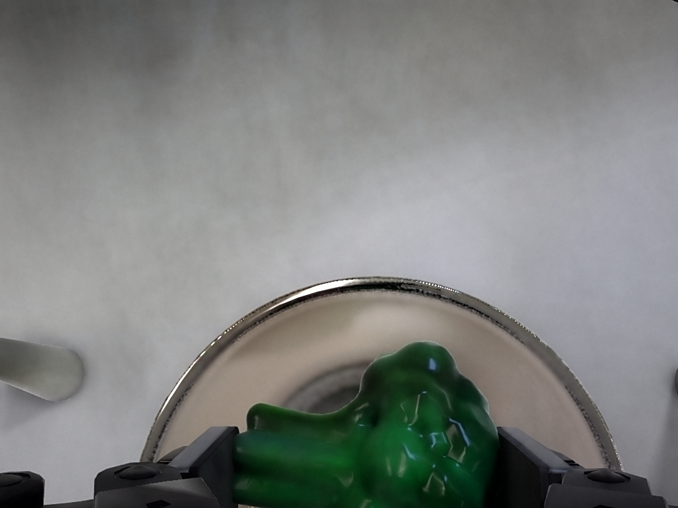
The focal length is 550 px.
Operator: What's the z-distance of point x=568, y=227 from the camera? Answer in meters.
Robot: about 0.288 meters
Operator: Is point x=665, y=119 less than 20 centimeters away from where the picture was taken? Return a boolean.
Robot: false
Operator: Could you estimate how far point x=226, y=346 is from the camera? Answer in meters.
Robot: about 0.210 meters
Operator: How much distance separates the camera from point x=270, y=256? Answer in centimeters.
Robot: about 29.0 centimeters
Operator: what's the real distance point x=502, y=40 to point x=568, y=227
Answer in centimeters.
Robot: about 11.0 centimeters
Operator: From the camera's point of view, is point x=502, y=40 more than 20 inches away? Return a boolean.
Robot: false
